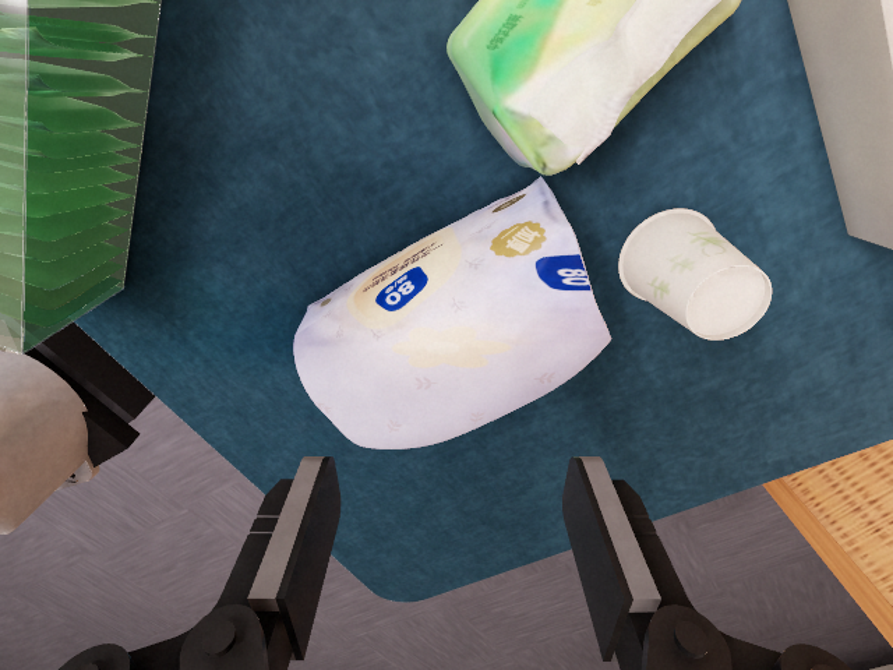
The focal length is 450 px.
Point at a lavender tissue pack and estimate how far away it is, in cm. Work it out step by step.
Pixel: (405, 360)
Endpoints: (316, 404), (584, 263)
Span in the image = √((584 − 316)² + (404 − 263)²) = 303 px
Actual span ≈ 19.2 cm
Distance = focal length × actual span ÷ span in the image = 450 × 19.2 ÷ 303 = 28.5 cm
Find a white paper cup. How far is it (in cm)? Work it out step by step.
Pixel: (657, 249)
Endpoints: (637, 226), (747, 330)
Span in the image = √((747 − 637)² + (330 − 226)²) = 151 px
Actual span ≈ 10.4 cm
Distance = focal length × actual span ÷ span in the image = 450 × 10.4 ÷ 151 = 31.0 cm
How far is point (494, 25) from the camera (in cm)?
22.7
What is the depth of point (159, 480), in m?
1.516
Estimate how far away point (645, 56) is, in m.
0.221
